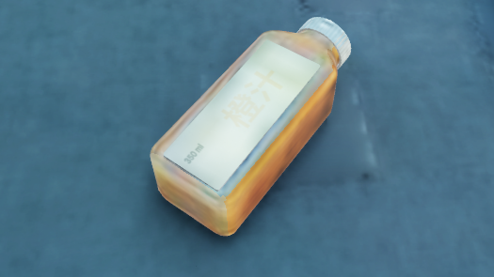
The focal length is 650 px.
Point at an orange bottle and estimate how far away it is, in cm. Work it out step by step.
Location: (286, 89)
Edges: (178, 208), (319, 32)
Size in pixels = sqrt((319 - 178)^2 + (208 - 32)^2) = 226 px
True size ≈ 14.8 cm
Distance from the camera = focal length * true size / size in pixels = 650 * 14.8 / 226 = 42.6 cm
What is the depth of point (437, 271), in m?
0.398
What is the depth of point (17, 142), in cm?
44.2
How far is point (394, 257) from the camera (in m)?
0.403
